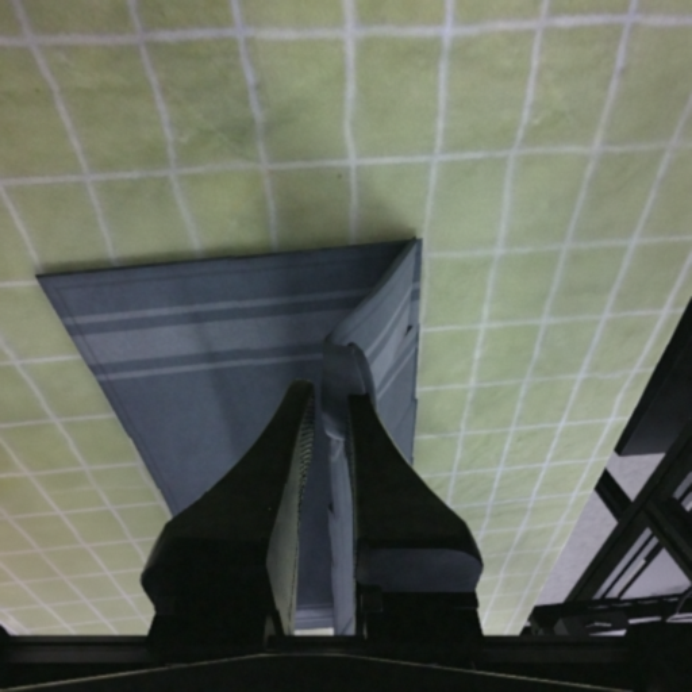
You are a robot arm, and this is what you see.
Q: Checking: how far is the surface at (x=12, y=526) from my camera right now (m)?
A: Close to 0.305 m.
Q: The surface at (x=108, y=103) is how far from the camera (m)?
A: I'd estimate 0.158 m.
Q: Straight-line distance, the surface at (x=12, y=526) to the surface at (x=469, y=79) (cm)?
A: The distance is about 43.2 cm.
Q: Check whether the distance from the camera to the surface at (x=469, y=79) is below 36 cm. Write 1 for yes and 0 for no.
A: 1
